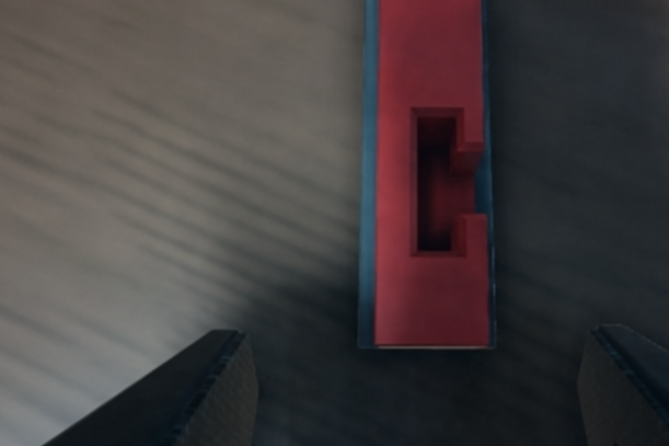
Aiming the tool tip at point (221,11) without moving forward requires 4.2 cm left and 4.0 cm up.
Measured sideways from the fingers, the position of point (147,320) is 5.2 cm left.
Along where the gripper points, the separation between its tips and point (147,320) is 1.9 cm.
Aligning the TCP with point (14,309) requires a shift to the left.
